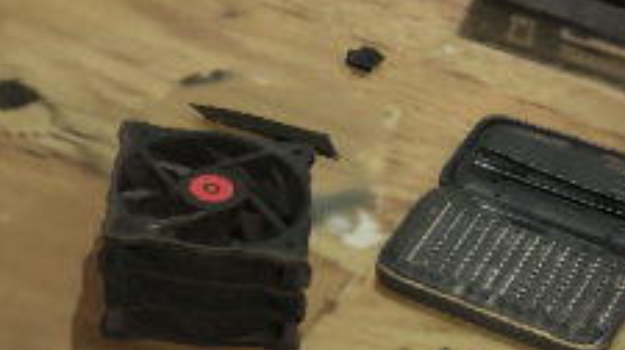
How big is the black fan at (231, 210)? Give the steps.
Physical span ≈ 11.7 cm
Endpoints: (111, 195), (308, 221)
Apparent span = √((308 - 111)² + (221 - 195)²) = 199 px
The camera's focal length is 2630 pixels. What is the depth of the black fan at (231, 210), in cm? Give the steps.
Distance = focal length × physical span / apparent span = 2630 × 11.7 / 199 = 154.6 cm
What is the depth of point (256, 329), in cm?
158.4
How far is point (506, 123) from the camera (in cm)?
181.4
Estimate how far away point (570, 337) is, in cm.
161.7
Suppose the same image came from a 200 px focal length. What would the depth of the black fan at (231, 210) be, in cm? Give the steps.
Distance = focal length × physical span / apparent span = 200 × 11.7 / 199 = 11.8 cm
